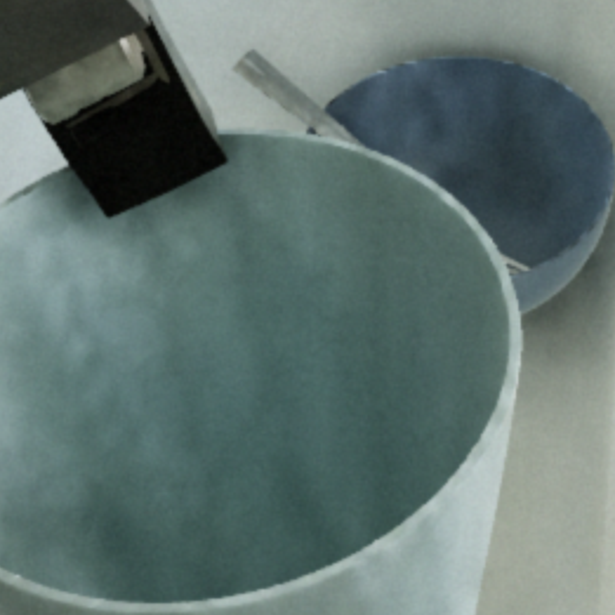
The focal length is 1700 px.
Please tell me the depth of the blue-green cup located at x=163, y=453 as seen from the camera. Measure in cm. Digits only.

30.1

Please tell me the depth of the spot at pixel x=149, y=427 as seen from the camera. Measure in cm. Digits only.

29.6

Please tell me the depth of the spot at pixel x=500, y=585 as seen from the camera. Measure in cm. Digits only.

80.0

Please tell me the depth of the spot at pixel x=274, y=243 as seen from the camera. Measure in cm. Digits only.

27.6

Please tell me the depth of the spot at pixel x=425, y=326 as seen from the camera. Measure in cm. Digits only.

26.8

